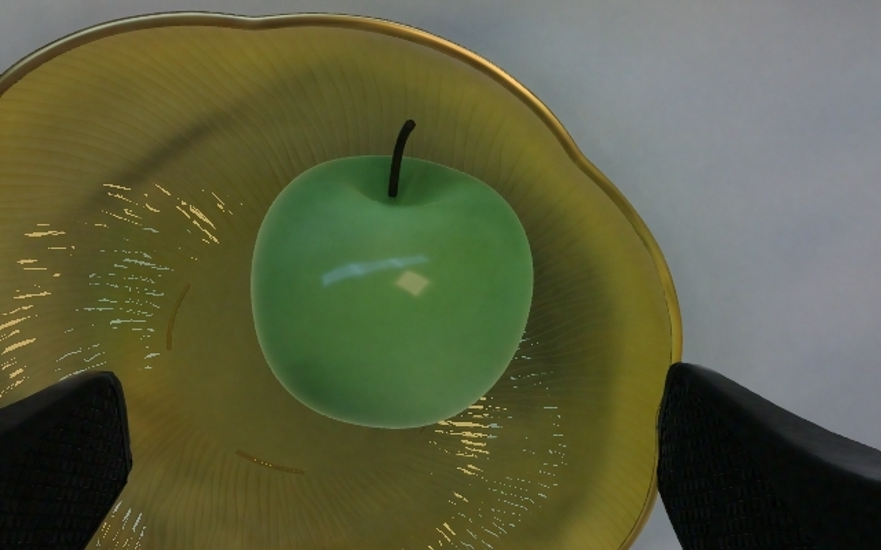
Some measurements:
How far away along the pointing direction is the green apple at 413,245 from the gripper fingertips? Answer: Roughly 3 cm.
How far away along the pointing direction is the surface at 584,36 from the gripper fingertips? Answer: Roughly 11 cm.
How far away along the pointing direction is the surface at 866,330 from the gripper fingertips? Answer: Roughly 11 cm.
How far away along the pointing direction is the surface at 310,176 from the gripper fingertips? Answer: Roughly 6 cm.
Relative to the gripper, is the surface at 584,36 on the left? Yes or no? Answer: No.
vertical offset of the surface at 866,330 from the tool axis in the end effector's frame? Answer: Down 3 cm.
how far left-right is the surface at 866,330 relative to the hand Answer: Right 17 cm.
